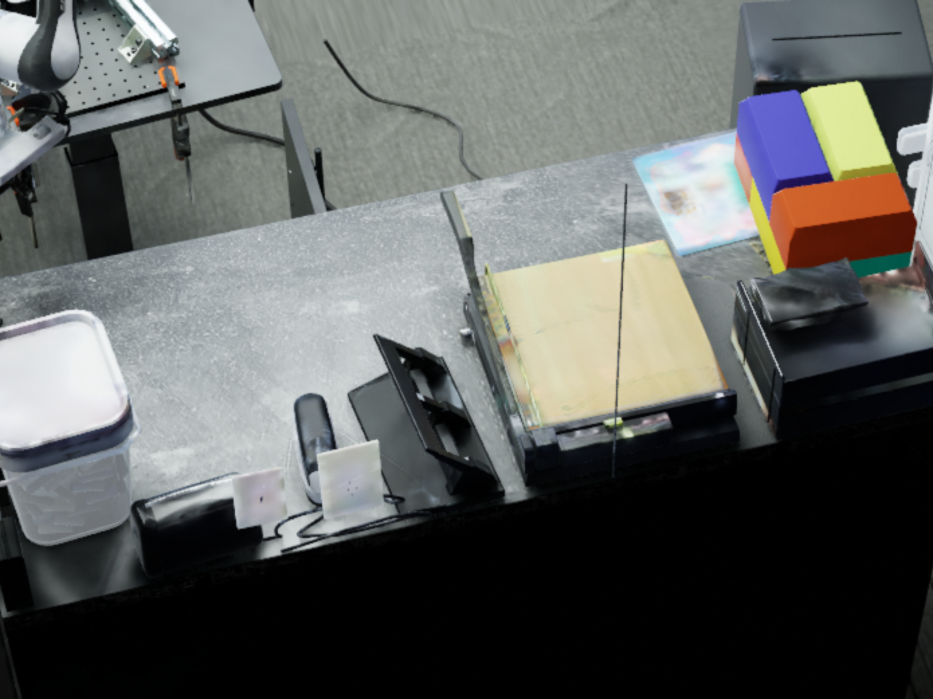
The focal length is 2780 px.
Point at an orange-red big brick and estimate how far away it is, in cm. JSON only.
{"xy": [875, 207], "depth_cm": 406.5}
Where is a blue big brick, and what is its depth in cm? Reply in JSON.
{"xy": [792, 156], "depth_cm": 412.9}
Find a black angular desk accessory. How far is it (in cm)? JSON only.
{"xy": [430, 411], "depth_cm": 391.8}
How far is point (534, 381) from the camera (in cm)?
397.9
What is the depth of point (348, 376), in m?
4.058
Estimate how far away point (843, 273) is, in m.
4.013
